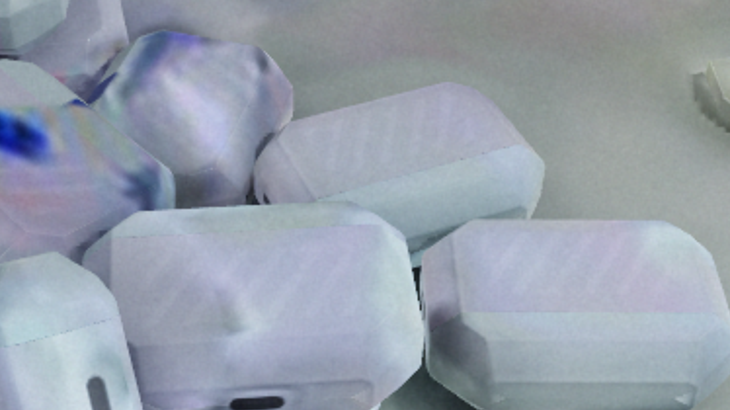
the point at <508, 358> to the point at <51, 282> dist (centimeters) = 8.8
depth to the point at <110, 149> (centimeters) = 27.3
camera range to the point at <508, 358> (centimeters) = 26.0
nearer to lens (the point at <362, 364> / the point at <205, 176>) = point at <362, 364>
